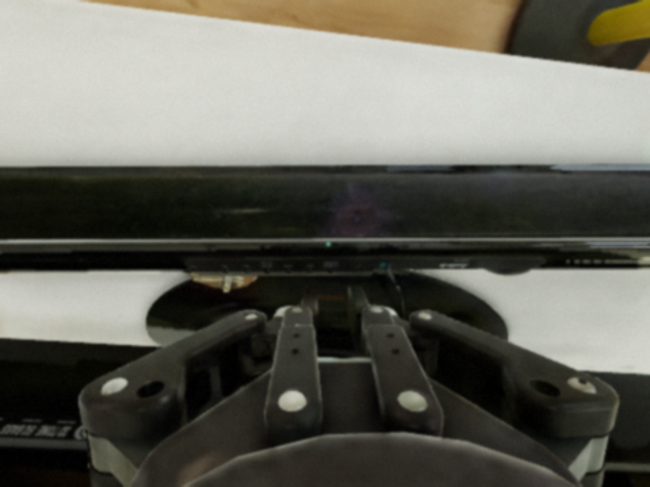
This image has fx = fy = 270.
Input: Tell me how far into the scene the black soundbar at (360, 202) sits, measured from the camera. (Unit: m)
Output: around 0.166 metres
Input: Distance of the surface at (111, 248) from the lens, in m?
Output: around 0.155 metres
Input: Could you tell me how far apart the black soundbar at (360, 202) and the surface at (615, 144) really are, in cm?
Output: around 21.1 centimetres
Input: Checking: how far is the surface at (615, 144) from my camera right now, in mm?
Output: around 208 millimetres
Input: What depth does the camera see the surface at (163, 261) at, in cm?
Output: around 16.2 centimetres
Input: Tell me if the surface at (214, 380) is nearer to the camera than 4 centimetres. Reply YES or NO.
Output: NO
